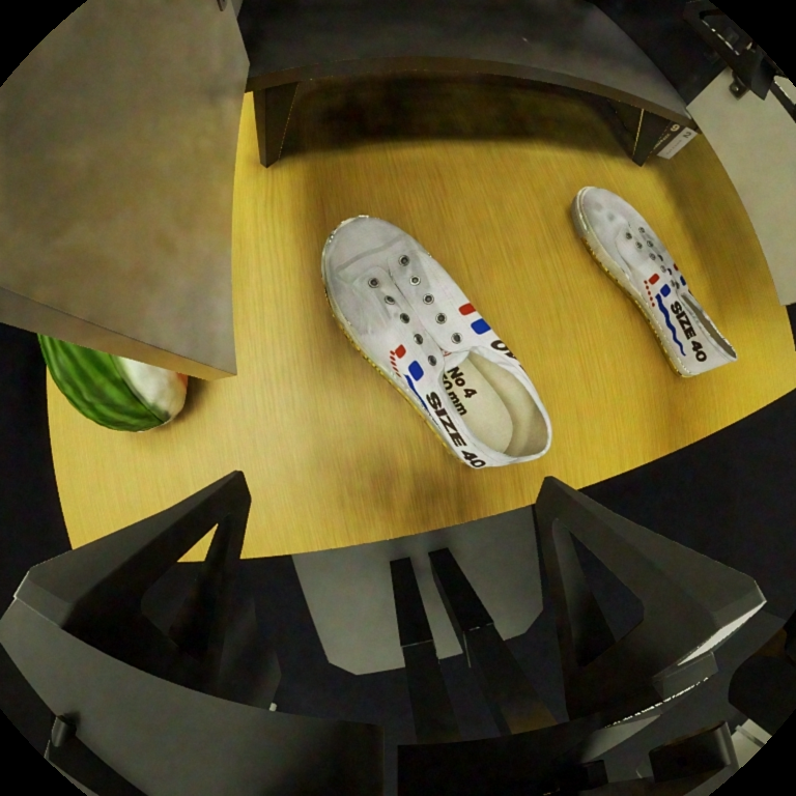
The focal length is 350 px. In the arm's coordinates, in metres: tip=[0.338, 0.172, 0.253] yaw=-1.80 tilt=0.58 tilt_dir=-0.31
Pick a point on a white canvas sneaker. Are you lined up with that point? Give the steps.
White canvas sneaker: pixel (474, 393)
Where the gripper would land: (381, 448)
Offset right in the picture ≈ 0.074 m
Offset up in the picture ≈ 0.047 m
Picture right, in the arm's axes = (cos(yaw), sin(yaw)) = (cos(-1.80), sin(-1.80)) = (-0.227, -0.974)
Picture up, in the arm's axes = (-sin(yaw), cos(yaw)) = (0.974, -0.227)
Move = offset right × picture right + offset up × picture up = 0.074 × (-0.227, -0.974) + 0.047 × (0.974, -0.227) = (0.029, -0.083) m
Goal = tip + move = (0.338, 0.172) + (0.029, -0.083) = (0.367, 0.089) m
Length of the move = √(0.029² + (-0.083)²) = 0.088 m
Lined up (within 0.02 m)? 0.088 ≥ 0.02, so no
